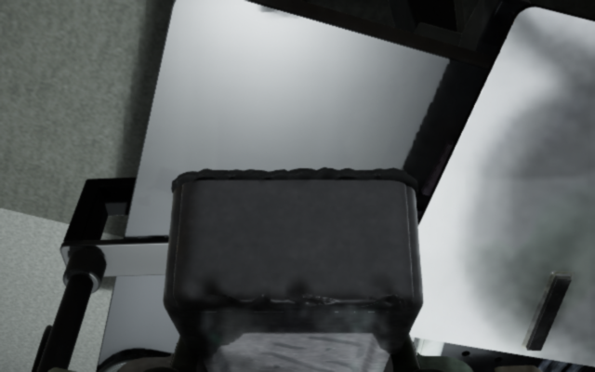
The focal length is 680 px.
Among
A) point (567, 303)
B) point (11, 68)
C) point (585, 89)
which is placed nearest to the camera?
point (585, 89)

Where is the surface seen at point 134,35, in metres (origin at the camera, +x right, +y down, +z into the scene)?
(-0.328, -0.302, 1.375)

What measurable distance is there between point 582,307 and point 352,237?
29.6 centimetres

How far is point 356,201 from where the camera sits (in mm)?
135

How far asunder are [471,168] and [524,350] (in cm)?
14.0

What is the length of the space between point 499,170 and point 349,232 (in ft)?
0.696

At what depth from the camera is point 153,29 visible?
4.484ft

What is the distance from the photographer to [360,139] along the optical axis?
1.244 feet

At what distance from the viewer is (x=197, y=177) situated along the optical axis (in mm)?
138

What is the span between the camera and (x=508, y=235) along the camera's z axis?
349 millimetres

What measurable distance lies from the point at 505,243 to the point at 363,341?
219 millimetres

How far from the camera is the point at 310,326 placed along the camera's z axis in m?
0.143

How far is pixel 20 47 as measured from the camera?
4.559 feet

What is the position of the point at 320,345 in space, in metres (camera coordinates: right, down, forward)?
(0.005, 0.036, 0.155)

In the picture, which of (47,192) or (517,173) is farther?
(47,192)

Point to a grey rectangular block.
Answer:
[293, 266]

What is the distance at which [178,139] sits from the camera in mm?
378

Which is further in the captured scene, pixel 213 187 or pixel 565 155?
pixel 565 155
